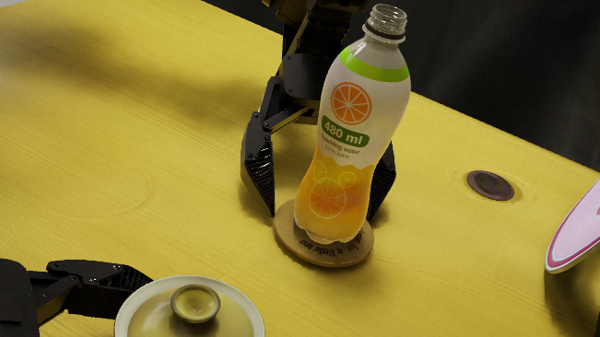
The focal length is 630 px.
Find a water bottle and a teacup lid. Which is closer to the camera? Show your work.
Water bottle: at (356, 149), depth ≈ 49.4 cm
Teacup lid: at (194, 336), depth ≈ 37.6 cm
Compare the depths: 37.6 < 49.4
Answer: teacup lid
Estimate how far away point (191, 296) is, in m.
0.39
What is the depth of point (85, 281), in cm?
39.1
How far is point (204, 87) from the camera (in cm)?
75.4
